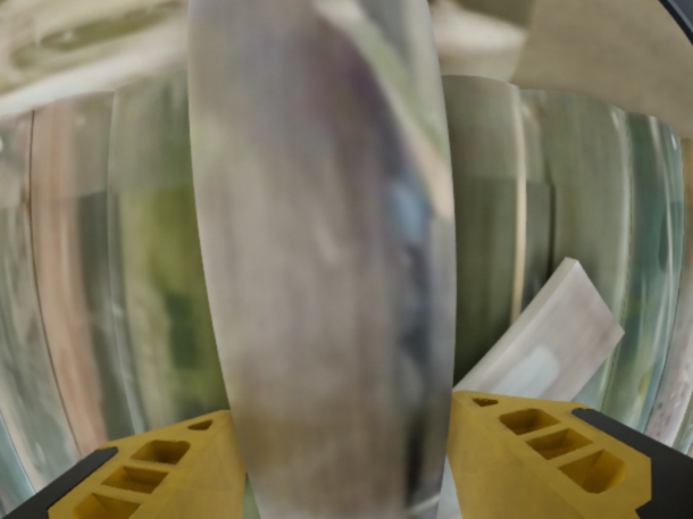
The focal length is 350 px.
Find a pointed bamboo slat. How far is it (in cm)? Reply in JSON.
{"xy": [367, 217], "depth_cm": 6.9}
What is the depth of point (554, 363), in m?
0.103
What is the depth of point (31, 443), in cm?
10.7
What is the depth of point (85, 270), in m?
0.101
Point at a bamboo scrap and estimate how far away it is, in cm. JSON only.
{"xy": [528, 351], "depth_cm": 10.2}
